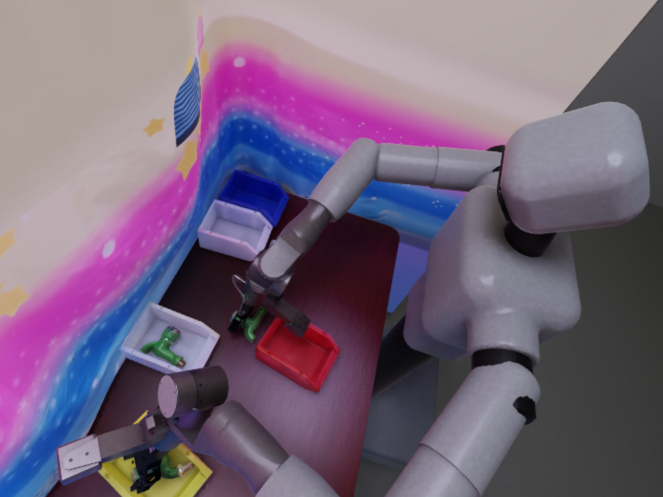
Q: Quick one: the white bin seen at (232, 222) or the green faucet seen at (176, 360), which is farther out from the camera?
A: white bin
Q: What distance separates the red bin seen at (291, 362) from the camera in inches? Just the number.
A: 36.0
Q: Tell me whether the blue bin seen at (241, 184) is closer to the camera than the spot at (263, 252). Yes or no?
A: No.
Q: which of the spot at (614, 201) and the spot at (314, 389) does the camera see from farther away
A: spot at (314, 389)
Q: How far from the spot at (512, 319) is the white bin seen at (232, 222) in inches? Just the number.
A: 32.5
